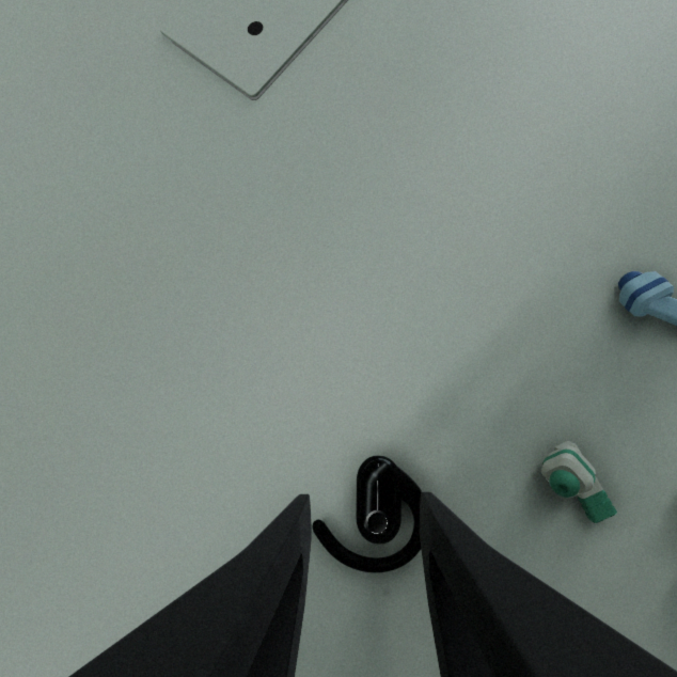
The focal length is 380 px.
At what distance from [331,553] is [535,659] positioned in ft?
0.359

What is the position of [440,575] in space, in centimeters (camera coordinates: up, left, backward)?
(-5.7, -2.5, -8.8)

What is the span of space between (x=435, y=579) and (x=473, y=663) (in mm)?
16

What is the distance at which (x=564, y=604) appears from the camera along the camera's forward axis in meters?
0.051

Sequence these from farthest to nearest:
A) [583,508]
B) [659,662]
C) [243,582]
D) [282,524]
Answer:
1. [583,508]
2. [282,524]
3. [243,582]
4. [659,662]

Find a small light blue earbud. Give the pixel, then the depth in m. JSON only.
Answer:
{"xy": [659, 300], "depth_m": 0.125}

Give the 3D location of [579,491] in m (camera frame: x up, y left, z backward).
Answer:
(-0.052, -0.080, -0.118)

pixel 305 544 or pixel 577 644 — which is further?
pixel 305 544

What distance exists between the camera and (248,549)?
7.2 cm

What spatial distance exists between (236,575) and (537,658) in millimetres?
45

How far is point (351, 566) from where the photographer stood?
0.137 m

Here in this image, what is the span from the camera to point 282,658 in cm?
7.9

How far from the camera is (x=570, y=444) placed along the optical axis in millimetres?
128

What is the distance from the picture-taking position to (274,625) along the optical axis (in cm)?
8.4

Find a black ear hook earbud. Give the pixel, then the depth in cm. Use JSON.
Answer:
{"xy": [381, 509], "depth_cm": 13.5}

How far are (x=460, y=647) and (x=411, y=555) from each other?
59 mm

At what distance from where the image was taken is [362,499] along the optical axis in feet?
0.451

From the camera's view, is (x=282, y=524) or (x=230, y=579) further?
(x=282, y=524)

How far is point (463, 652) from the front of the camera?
0.077 meters
